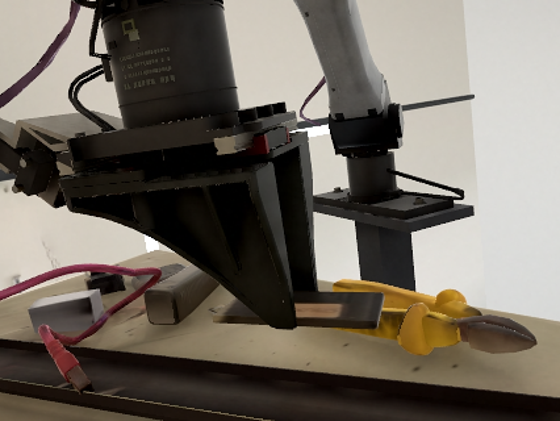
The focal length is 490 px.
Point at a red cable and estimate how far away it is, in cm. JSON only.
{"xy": [55, 342], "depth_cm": 28.7}
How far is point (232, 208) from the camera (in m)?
0.219
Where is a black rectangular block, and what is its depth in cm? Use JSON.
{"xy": [341, 309], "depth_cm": 23.0}
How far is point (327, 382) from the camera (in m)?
0.255
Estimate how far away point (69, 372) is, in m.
0.272
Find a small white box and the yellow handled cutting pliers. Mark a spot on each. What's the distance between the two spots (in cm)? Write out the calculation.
Small white box: pixel (80, 317), depth ~ 38.4 cm
Yellow handled cutting pliers: pixel (420, 312), depth ~ 27.4 cm
Difference in the image plane ~ 22.9 cm
Depth difference = 38.4 - 27.4 = 11.0 cm
Total distance = sqrt(difference in the image plane**2 + depth difference**2) = sqrt(22.9**2 + 11.0**2) = 25.4 cm
